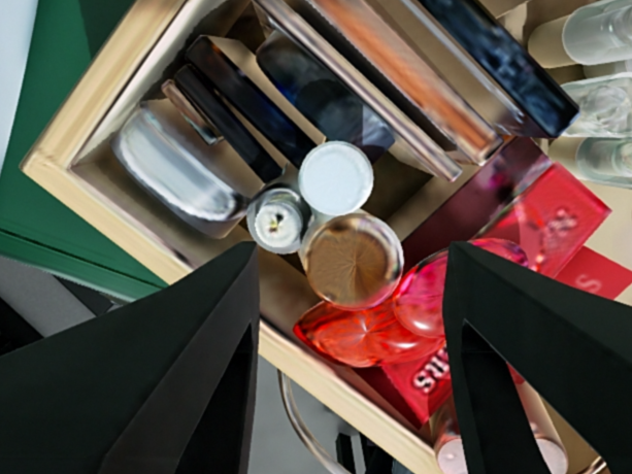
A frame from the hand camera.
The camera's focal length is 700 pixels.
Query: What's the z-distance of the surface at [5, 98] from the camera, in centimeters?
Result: Approximately 25.5 cm
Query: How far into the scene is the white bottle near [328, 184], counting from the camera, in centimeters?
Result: Approximately 16.0 cm
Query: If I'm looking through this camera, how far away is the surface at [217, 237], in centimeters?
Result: Approximately 19.8 cm
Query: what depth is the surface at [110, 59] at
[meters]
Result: Approximately 0.168 m
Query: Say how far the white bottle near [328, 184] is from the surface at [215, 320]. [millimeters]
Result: Approximately 91 mm
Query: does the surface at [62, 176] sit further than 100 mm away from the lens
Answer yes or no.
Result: Yes
